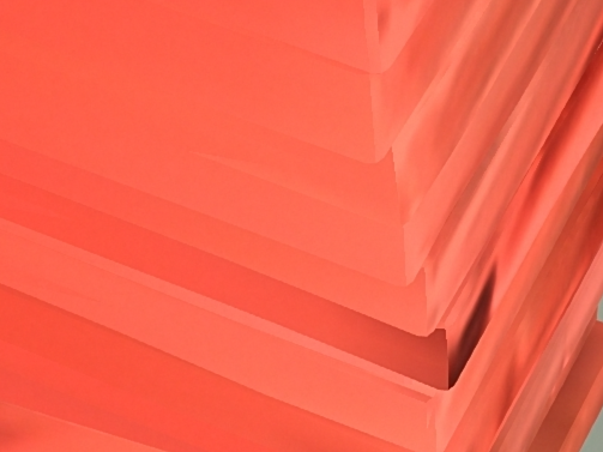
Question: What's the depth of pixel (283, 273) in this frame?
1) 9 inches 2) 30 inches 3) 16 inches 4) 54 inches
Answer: 3

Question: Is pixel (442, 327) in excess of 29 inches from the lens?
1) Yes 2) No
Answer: 2

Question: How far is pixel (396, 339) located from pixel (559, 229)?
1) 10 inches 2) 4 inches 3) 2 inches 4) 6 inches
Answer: 2

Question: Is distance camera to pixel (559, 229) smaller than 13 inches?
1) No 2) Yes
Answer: 1

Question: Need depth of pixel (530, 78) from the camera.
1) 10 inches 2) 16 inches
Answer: 2

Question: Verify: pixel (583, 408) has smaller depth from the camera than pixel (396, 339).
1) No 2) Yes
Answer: 1

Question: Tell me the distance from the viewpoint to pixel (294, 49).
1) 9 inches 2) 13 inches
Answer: 2

